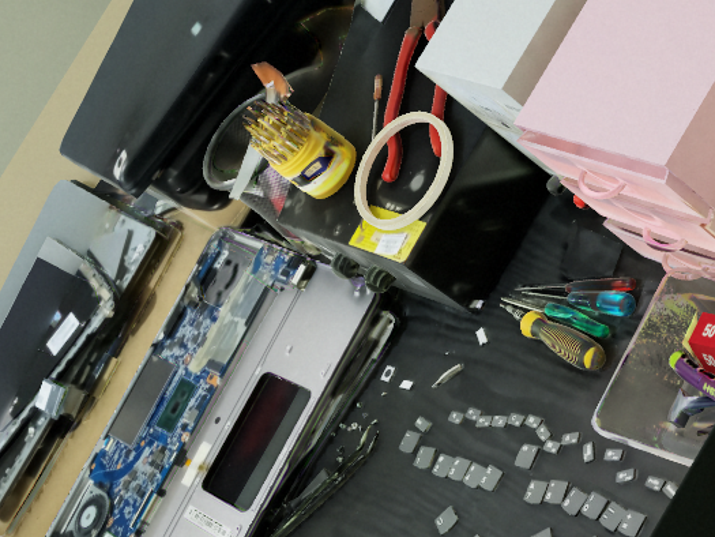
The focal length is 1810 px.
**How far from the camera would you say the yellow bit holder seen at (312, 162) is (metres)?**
About 1.29 metres

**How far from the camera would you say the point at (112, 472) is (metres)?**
About 1.43 metres

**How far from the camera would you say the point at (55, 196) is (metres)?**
About 1.71 metres

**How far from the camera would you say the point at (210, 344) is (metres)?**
About 1.41 metres

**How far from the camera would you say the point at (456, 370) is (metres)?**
About 1.23 metres

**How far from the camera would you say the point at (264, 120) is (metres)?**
About 1.29 metres

